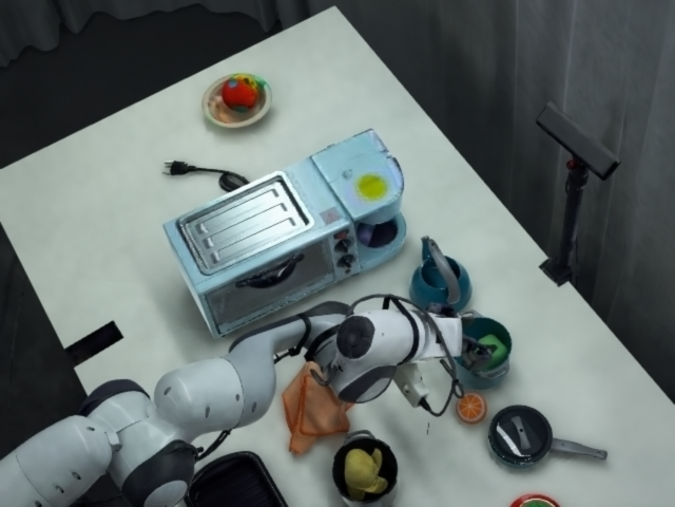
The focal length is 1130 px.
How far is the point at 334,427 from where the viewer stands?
2.066 m

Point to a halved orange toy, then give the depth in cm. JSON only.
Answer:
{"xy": [466, 409], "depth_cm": 204.4}

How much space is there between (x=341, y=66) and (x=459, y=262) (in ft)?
2.076

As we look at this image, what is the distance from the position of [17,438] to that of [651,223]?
1838 millimetres

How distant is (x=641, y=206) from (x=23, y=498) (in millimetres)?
1144

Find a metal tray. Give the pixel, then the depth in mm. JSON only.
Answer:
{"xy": [219, 245], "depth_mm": 2110}

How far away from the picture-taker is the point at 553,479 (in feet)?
6.554

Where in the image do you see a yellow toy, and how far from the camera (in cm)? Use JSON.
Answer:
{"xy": [364, 471], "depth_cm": 191.8}

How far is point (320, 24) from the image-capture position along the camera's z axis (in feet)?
8.775

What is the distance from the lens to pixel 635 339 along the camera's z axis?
7.532 ft

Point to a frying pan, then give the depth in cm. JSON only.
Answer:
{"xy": [565, 447], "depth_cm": 200.1}

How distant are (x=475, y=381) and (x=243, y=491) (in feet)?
1.532

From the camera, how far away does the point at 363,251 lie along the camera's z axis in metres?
2.252

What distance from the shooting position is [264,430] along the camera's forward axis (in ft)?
6.911

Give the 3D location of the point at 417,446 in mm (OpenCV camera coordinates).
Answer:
(145, 351, 2058)

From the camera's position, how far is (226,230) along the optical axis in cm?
212.5

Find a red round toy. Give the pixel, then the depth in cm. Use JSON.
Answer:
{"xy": [240, 92], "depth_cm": 248.6}

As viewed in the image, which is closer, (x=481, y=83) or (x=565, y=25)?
(x=565, y=25)

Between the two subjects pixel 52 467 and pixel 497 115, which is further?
pixel 497 115

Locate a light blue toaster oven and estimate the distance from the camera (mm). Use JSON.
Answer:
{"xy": [348, 192], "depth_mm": 2130}

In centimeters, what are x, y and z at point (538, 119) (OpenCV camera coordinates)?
(34.5, -22.9, 194.2)

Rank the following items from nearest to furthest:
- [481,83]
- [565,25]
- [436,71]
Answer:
[565,25]
[481,83]
[436,71]

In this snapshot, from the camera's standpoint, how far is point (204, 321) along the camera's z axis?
2.251m
